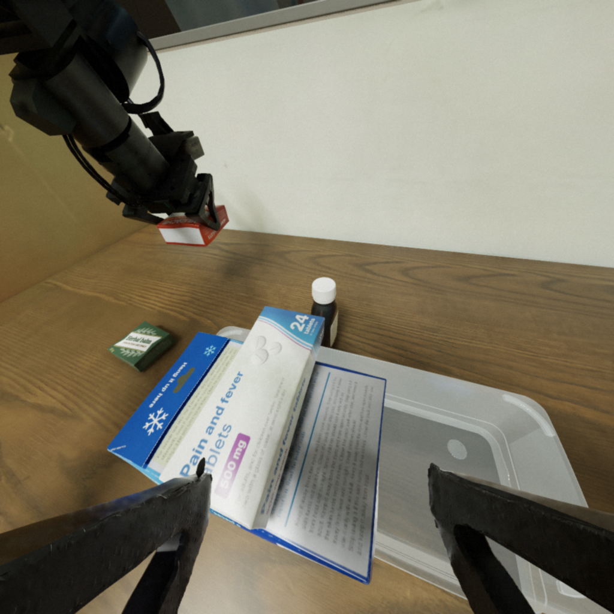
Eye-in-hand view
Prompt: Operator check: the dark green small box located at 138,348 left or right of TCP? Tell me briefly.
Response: Left.

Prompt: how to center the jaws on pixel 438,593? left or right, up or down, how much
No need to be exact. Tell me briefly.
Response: Move 10 centimetres to the right and 15 centimetres down.

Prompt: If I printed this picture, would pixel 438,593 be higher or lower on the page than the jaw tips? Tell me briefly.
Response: In the picture, pixel 438,593 appears lower than the jaw tips.

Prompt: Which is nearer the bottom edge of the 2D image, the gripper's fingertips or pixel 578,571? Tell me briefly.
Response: Pixel 578,571 is nearer the bottom of the 2D image than the gripper's fingertips.

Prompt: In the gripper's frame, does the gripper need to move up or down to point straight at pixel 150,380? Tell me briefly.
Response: It's down.

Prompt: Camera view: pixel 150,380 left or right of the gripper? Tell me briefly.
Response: Pretty sure it's left.

